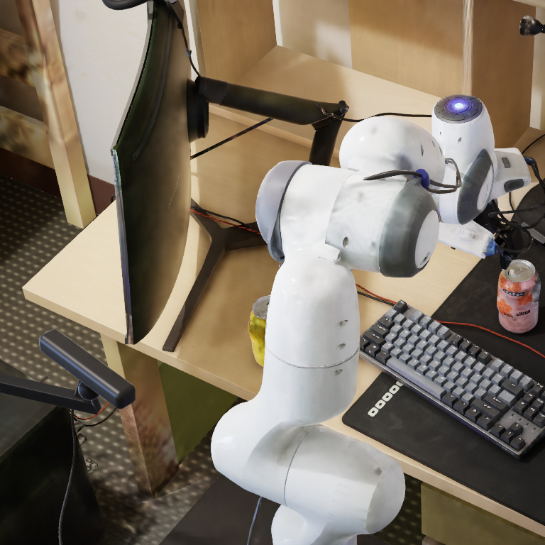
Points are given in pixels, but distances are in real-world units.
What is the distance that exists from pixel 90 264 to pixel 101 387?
762 mm

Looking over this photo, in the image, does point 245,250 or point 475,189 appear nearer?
point 475,189

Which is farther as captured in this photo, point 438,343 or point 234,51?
point 234,51

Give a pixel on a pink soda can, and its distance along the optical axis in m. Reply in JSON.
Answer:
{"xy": [516, 292], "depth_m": 2.298}

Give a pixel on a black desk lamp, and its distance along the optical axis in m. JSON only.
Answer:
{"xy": [531, 26], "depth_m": 2.194}

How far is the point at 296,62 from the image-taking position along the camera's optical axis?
296.0 centimetres

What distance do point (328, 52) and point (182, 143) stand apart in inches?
32.62

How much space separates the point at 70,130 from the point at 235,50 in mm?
901

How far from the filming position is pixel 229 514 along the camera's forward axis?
2.188 m

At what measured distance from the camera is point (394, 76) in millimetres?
2869

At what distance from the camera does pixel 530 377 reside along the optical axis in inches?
88.37

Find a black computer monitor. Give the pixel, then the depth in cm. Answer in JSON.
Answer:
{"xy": [162, 143], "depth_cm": 210.9}

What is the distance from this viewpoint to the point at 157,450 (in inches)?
121.90

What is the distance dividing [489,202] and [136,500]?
1382mm

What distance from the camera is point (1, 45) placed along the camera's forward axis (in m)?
3.571

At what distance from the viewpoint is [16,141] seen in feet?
12.489

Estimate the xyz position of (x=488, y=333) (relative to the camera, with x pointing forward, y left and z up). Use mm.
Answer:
(2376, -366, -103)

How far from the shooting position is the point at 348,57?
295.9cm

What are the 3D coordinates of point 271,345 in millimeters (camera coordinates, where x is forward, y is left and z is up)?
(1610, 1, -83)

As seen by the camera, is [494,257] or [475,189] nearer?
[475,189]
